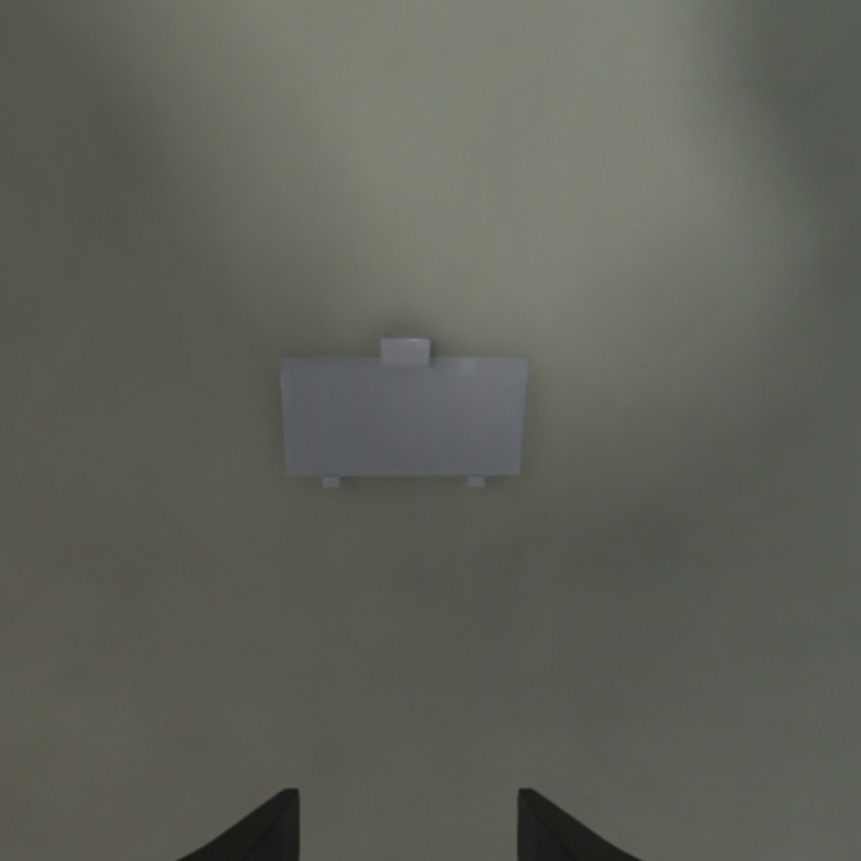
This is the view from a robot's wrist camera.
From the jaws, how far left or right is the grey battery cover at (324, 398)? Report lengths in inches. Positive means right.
-0.8
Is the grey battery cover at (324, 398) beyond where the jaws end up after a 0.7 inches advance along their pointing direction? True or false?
True
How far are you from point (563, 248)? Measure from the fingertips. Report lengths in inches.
4.6
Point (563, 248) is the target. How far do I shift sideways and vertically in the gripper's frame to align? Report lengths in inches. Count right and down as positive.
(1.4, -4.3)
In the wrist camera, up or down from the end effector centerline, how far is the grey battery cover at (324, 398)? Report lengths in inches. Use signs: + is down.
-3.0
